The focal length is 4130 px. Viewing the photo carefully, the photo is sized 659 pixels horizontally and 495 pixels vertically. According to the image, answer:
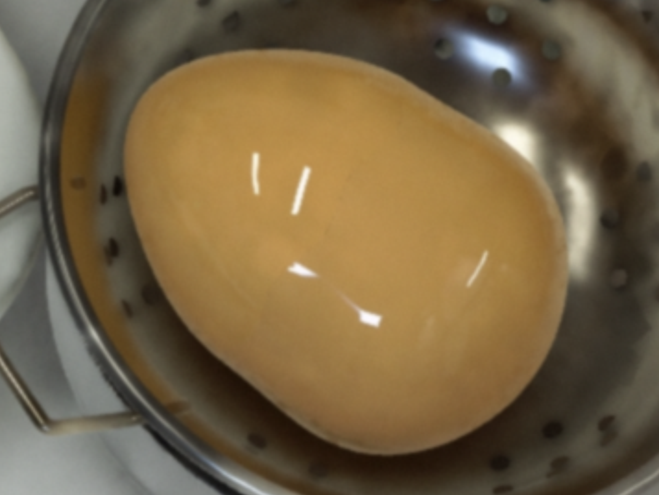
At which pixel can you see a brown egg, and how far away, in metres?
[301, 207], 0.524 metres

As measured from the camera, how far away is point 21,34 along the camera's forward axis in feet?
1.919

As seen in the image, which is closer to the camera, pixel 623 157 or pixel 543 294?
pixel 543 294

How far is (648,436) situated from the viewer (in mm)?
540

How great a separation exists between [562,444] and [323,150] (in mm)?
59

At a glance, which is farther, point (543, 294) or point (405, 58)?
point (405, 58)

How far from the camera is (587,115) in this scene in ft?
1.895

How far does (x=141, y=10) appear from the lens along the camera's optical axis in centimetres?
55.2

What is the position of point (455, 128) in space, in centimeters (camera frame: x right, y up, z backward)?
(1.6, 1.5, -53.5)

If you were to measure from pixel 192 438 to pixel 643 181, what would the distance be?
85mm

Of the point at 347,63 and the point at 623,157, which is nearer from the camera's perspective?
the point at 347,63

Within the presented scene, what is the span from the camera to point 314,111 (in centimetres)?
52.8

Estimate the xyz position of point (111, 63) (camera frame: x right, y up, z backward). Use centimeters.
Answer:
(-2.9, 2.4, -54.8)

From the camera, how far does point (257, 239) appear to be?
0.525 m

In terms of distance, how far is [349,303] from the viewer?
52.4 cm

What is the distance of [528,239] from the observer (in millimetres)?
530

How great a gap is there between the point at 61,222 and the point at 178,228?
0.049 feet

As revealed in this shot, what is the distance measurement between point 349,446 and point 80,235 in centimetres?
4.5
